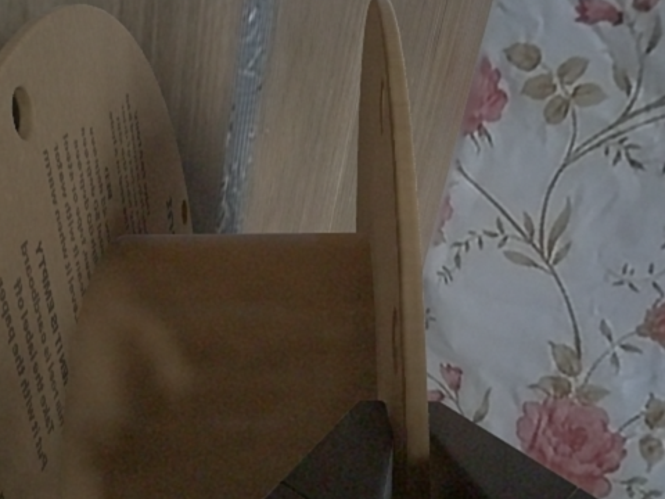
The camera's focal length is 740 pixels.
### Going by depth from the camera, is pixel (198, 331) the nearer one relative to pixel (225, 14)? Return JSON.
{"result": true}

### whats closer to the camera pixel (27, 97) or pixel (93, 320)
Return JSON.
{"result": "pixel (27, 97)"}

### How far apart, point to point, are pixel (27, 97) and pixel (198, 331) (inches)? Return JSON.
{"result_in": 2.1}

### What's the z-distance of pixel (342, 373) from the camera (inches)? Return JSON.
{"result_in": 5.5}

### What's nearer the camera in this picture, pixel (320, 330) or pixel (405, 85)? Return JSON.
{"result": "pixel (405, 85)"}

